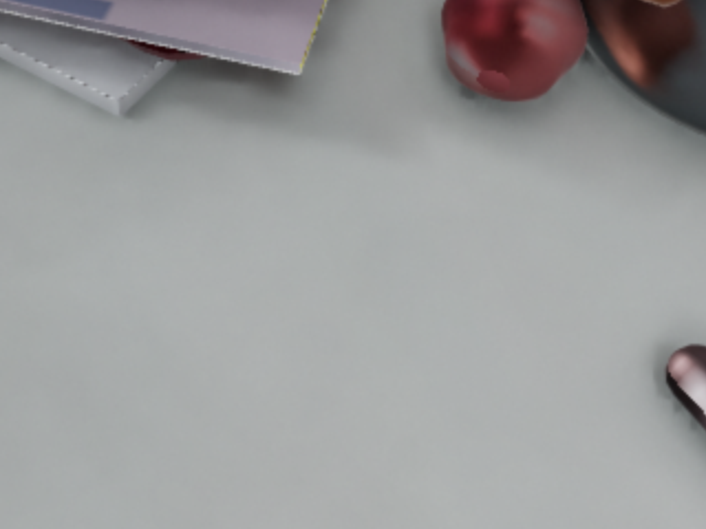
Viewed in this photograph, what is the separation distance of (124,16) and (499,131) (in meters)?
0.135

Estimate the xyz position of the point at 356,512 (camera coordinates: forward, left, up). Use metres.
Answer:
(0.281, -0.001, -0.066)

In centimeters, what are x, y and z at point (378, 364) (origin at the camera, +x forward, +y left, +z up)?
(30.9, -0.7, -3.0)

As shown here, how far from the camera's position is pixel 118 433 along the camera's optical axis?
28.7cm

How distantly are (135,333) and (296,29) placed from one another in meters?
0.111

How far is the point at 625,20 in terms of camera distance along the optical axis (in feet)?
1.211

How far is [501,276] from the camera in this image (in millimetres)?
334

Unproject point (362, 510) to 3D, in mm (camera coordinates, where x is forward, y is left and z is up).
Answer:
(281, -3, -66)

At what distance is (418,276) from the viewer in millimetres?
331

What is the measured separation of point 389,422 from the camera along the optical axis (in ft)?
0.979

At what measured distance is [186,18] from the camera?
337 mm

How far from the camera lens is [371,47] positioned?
394 millimetres

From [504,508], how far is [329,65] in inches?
7.04

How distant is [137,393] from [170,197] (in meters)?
0.073

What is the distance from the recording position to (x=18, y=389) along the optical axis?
0.292 meters

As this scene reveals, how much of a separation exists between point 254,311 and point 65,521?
0.269 feet

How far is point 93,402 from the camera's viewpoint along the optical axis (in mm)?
292
